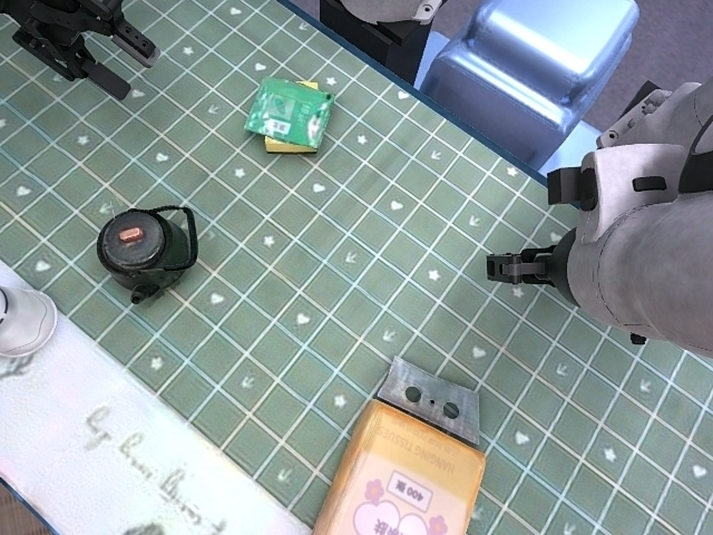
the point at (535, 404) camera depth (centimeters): 54
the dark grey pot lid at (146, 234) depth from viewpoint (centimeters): 48
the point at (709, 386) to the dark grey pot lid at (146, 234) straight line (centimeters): 70
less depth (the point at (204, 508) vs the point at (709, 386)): point at (204, 508)
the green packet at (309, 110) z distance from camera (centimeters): 59
